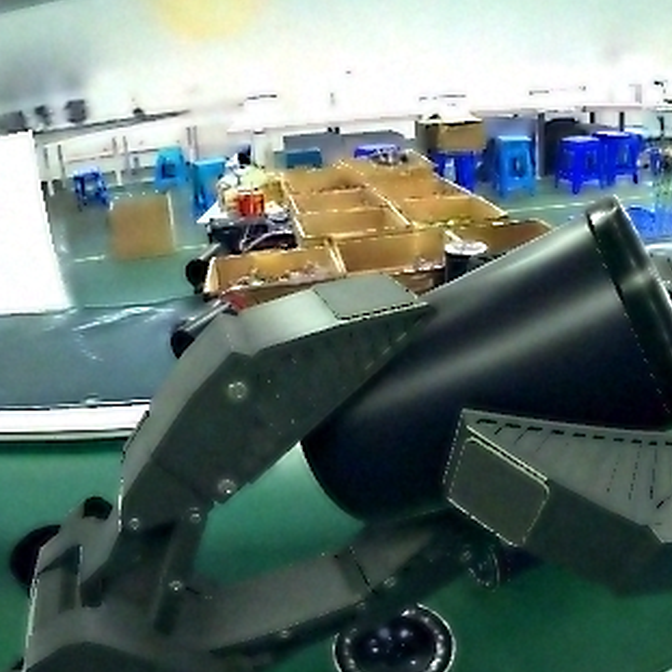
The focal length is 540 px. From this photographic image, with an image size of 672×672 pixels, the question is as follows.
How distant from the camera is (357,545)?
0.18 m

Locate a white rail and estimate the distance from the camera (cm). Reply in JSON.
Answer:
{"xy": [57, 431], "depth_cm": 59.2}

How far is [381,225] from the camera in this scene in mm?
1149

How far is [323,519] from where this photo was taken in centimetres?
46.9

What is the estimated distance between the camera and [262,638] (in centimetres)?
16.0

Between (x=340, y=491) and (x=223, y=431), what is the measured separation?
0.123 ft

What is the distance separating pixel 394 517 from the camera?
149 millimetres

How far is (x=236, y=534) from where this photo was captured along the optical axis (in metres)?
0.46

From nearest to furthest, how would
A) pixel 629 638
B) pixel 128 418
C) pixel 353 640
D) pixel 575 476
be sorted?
1. pixel 575 476
2. pixel 353 640
3. pixel 629 638
4. pixel 128 418

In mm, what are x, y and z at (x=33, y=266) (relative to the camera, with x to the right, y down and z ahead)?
(-1096, -204, 1743)

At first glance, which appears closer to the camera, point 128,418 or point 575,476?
point 575,476

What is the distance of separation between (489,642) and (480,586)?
0.05 m

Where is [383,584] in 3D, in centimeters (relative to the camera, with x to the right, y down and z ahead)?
(1.4, 8.3, 16.7)

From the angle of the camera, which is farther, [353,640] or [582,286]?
[353,640]

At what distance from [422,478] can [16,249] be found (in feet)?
6.41

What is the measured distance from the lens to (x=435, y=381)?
0.408 ft

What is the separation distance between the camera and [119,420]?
613 mm

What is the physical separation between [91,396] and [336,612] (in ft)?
1.97
